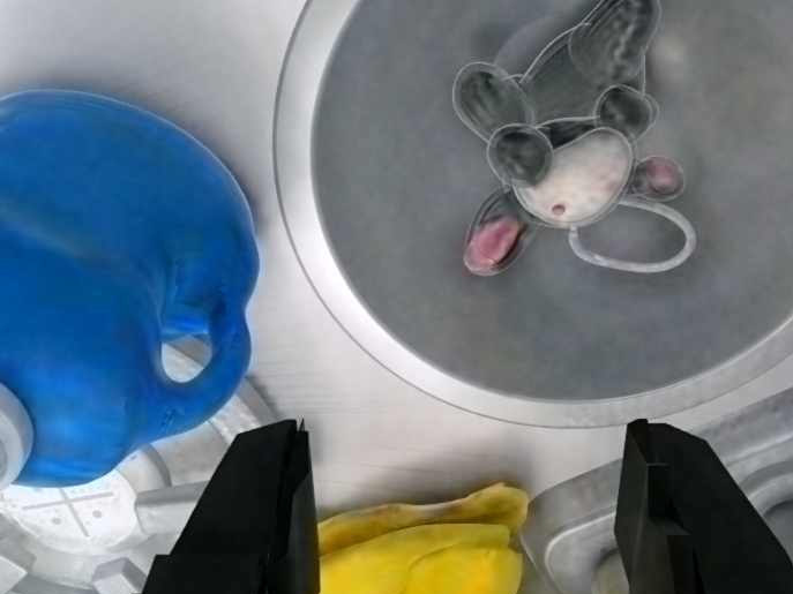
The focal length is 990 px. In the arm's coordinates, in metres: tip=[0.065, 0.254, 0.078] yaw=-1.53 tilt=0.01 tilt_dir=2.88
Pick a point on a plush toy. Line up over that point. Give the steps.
Plush toy: pixel (577, 164)
Spot straight below the gripper: (461, 130)
Gap right in the picture ≈ 0.029 m
Gap up in the picture ≈ 0.010 m (measured parallel to the ground, though from here the point appears below the landing spot)
Picture right, in the arm's axes = (cos(yaw), sin(yaw)) = (cos(-1.53), sin(-1.53)) = (0.041, -0.999)
Picture up, in the arm's axes = (-sin(yaw), cos(yaw)) = (0.999, 0.041)
Move = gap right * picture right + gap up * picture up = 0.029 * (0.041, -0.999) + 0.010 * (0.999, 0.041) = (0.011, -0.029) m
Goal = tip + move = (0.065, 0.254) + (0.011, -0.029) = (0.076, 0.225) m
Distance to move = sqrt(0.011^2 + (-0.029)^2) = 0.031 m
Lined up before the move (within 0.02 m)? 0.031 >= 0.02, so no
